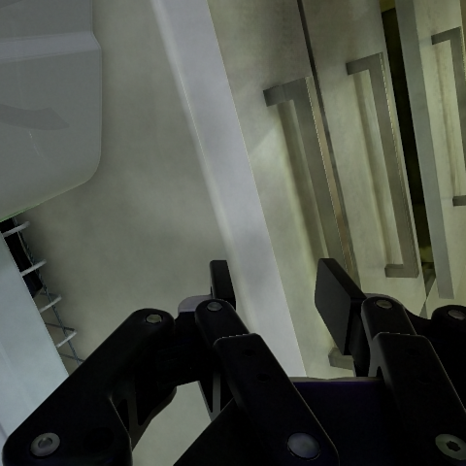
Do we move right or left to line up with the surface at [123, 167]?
Left.
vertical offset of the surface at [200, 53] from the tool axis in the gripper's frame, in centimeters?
Up: 9 centimeters.
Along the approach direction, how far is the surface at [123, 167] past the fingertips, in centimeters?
8 centimeters.
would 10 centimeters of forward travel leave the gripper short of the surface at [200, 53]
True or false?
False.
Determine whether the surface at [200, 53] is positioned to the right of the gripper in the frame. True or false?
False.
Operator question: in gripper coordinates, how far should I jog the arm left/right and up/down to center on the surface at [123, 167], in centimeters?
Left: 7 centimeters, then up: 3 centimeters.
